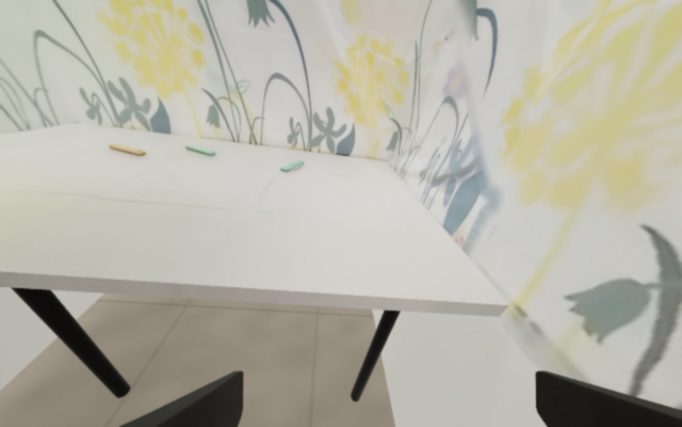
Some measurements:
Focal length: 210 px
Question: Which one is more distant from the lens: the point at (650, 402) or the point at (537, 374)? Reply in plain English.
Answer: The point at (537, 374) is the more distant one.

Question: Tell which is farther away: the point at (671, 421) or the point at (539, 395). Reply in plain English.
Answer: The point at (539, 395) is the farther one.

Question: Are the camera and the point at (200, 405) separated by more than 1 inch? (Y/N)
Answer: Y

